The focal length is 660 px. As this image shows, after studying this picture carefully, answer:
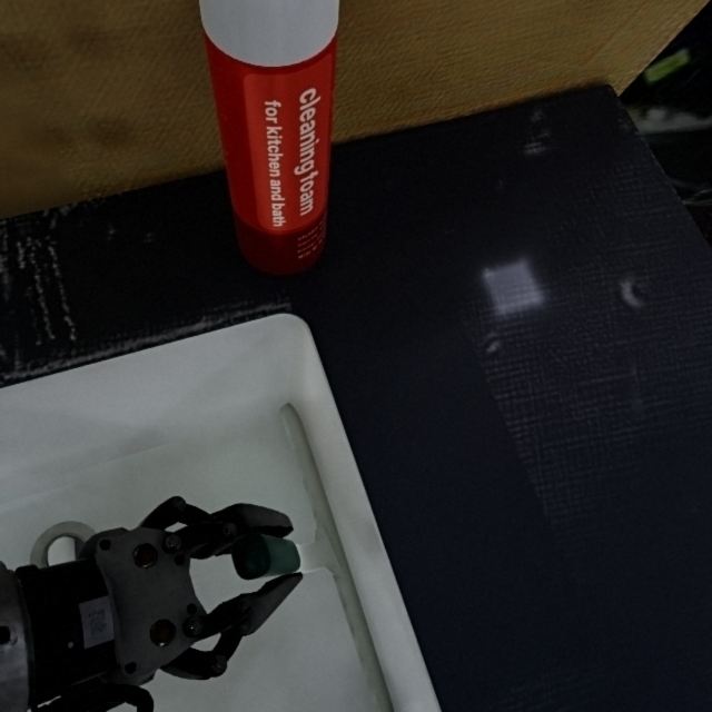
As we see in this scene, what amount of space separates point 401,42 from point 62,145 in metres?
0.216

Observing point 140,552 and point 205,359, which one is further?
point 205,359

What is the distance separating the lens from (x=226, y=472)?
55.4cm

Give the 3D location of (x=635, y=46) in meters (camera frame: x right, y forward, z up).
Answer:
(0.212, 0.503, 0.234)

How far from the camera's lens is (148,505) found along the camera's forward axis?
1.771 feet

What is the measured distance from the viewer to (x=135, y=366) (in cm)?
43.6

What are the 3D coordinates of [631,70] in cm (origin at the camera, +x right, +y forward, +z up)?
(22.5, 54.2, 23.3)

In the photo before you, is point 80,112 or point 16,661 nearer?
point 16,661

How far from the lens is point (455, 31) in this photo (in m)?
0.413

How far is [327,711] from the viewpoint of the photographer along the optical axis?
49.2 cm

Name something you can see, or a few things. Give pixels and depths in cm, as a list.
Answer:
- squeegee (259, 561): 32.3 cm
- red spray can (278, 194): 36.4 cm

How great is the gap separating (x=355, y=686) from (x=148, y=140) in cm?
41.3

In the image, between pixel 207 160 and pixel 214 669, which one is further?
pixel 207 160

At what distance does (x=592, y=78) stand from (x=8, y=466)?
0.547 meters

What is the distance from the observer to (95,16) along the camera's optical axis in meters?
0.321

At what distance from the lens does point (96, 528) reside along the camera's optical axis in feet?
1.739

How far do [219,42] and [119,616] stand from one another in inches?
10.62

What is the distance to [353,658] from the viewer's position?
19.76 inches
